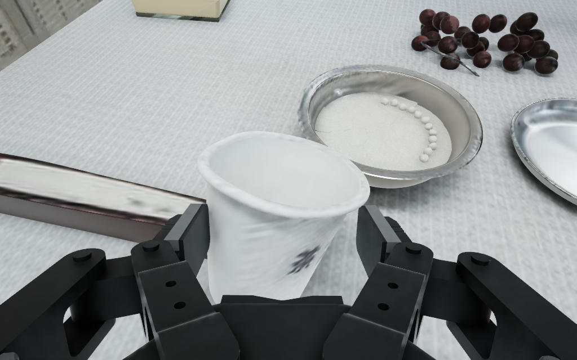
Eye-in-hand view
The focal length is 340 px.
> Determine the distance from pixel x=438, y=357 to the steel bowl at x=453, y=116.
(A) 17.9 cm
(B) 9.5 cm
A
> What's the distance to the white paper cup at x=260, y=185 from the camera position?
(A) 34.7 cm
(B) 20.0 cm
B
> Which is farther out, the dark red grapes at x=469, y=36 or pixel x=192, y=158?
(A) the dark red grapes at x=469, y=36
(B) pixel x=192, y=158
A
